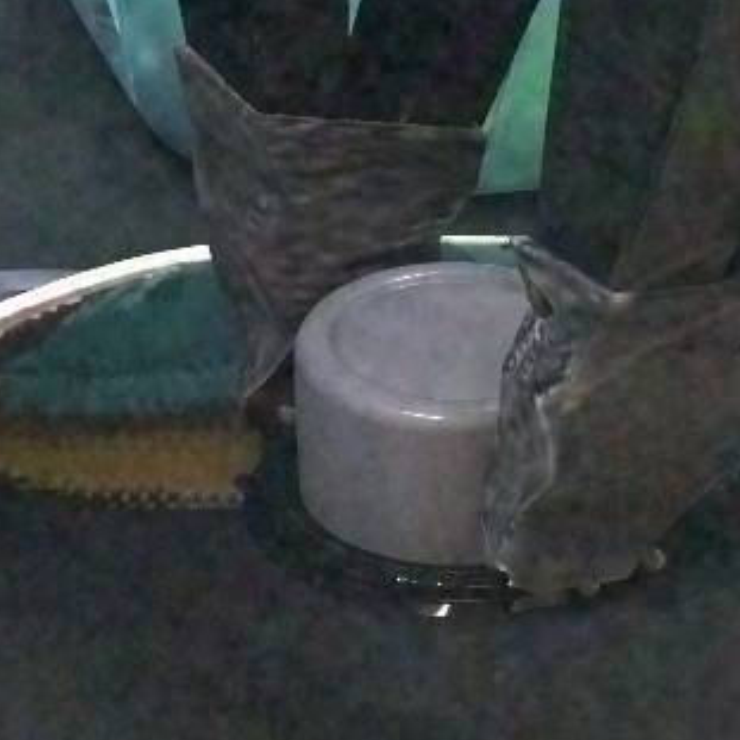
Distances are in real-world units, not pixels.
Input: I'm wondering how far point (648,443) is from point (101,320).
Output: 7.2 cm
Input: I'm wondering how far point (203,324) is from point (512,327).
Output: 4.4 cm
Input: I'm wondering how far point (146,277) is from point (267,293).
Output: 4.3 cm
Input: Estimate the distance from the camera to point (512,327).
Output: 44.0 cm
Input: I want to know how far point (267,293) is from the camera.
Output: 44.7 cm
